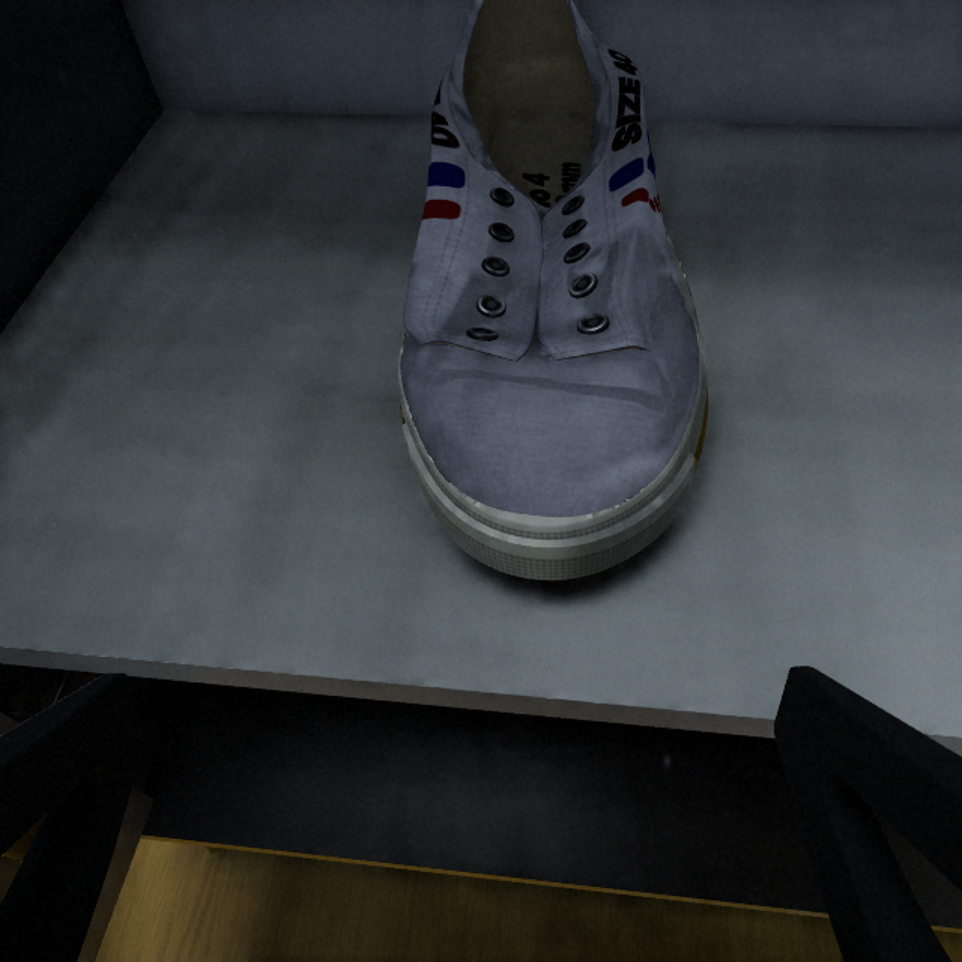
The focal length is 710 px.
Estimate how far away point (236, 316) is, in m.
0.28
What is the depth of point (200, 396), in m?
0.25
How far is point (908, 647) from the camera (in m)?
0.19
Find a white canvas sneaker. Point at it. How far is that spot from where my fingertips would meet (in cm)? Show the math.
Where the fingertips would meet: at (462, 700), depth: about 10.9 cm
White canvas sneaker: at (605, 402), depth: about 18.4 cm
Forward = object depth - fingertip depth = 18.4 - 10.9 = 7.5 cm
Right of the fingertips: about 3.5 cm
Down from the fingertips: about -5.4 cm
Total distance = sqrt(forward^2 + right^2 + down^2) = sqrt(7.5^2 + 3.5^2 + (-5.4)^2) = 9.9 cm
